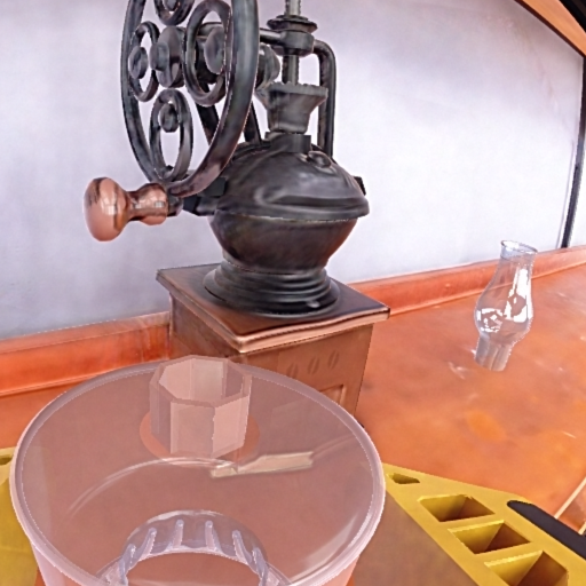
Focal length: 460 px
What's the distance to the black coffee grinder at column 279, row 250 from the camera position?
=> 19.2 cm
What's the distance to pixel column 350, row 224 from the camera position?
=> 20.1 cm
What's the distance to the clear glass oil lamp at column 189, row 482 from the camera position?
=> 6.3 cm
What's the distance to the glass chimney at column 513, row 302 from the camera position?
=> 32.7 cm
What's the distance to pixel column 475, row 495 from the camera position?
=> 7.6 cm
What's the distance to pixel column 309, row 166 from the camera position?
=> 18.6 cm
